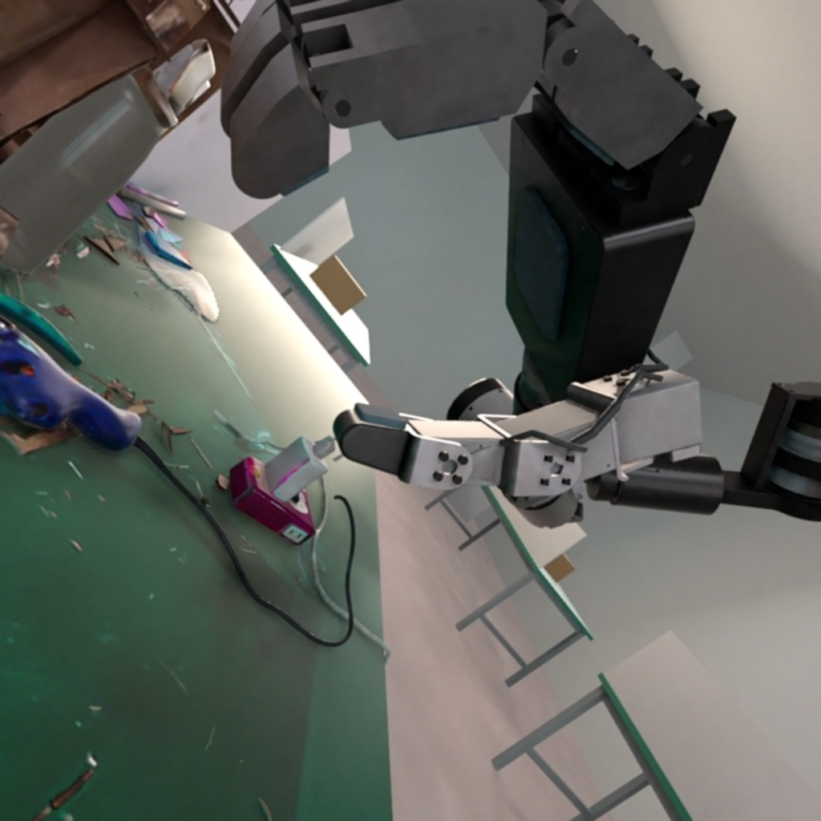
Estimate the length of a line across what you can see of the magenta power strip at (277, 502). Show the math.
Actual size ≈ 10.7 cm
Endpoints: (229, 472), (315, 527)
Apparent size = √((315 - 229)² + (527 - 472)²) = 102 px
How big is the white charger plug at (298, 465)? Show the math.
Actual size ≈ 8.0 cm
Endpoints: (268, 487), (334, 439)
Apparent size = √((334 - 268)² + (487 - 439)²) = 82 px
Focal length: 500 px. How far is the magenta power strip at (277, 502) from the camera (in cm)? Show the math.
Depth = focal length × actual size / apparent size = 500 × 10.7 / 102 = 52.5 cm
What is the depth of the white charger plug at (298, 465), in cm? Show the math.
Depth = focal length × actual size / apparent size = 500 × 8.0 / 82 = 48.8 cm
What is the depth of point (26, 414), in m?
0.297
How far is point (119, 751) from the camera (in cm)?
24.1
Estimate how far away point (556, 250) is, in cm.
20.8
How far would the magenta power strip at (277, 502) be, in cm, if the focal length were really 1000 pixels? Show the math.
Depth = focal length × actual size / apparent size = 1000 × 10.7 / 102 = 104.9 cm
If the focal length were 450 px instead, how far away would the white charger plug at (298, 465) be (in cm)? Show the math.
Depth = focal length × actual size / apparent size = 450 × 8.0 / 82 = 43.9 cm
